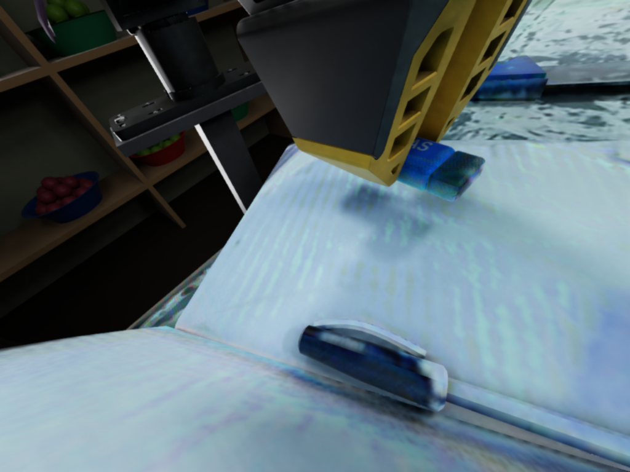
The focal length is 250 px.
Operator: What's the distance to the blue lighter at (426, 157) from the camera position in millimetres? Just the number.
Robot: 95
Operator: Checking: how far is point (451, 391) from my camera right now in millimetres? Just the number.
Robot: 63
Operator: Not the pixel distance, the real one: how far is the pen at (562, 427) from the knife at (510, 72) in millimetres? Just the number.
Robot: 219
Operator: Tell me which of the pen at (562, 427) and point (573, 92) sits nearer to the lens.
Robot: pen at (562, 427)
Operator: Hey, which is nearer the camera, point (143, 190) or the knife at (510, 72)?
Robot: knife at (510, 72)
Operator: Estimate depth: point (107, 287). Give it in millimetres. Just the number.
Robot: 1244
Operator: Assess if point (135, 297) is at a larger distance from the camera than point (239, 305).
Robot: Yes
